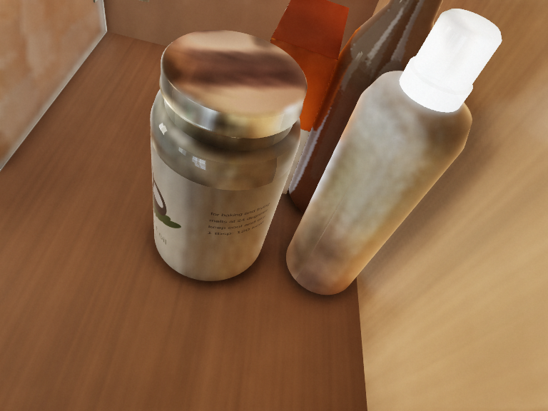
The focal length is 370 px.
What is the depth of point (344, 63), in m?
0.230
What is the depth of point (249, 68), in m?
0.181
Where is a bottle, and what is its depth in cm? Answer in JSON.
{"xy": [399, 129], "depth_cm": 16.2}
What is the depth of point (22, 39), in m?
0.280
